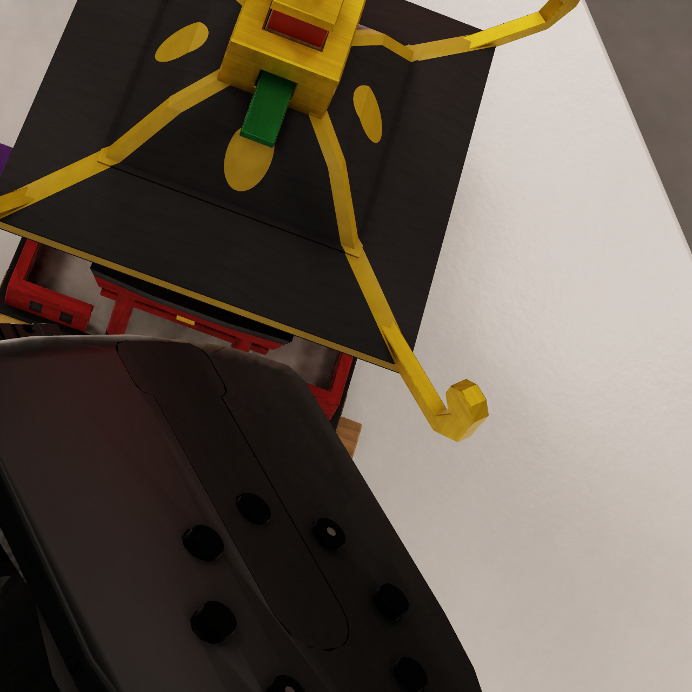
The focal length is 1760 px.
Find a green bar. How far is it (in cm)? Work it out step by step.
Location: (269, 113)
Edges: (250, 102), (284, 115)
Apparent span = sqrt((284 - 250)^2 + (115 - 102)^2) = 36 px
Physical span: about 1.0 cm
Depth = focal length * physical span / apparent span = 1760 * 1.0 / 36 = 48.9 cm
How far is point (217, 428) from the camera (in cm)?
28.4
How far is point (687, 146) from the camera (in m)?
1.819
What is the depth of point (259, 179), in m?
0.502
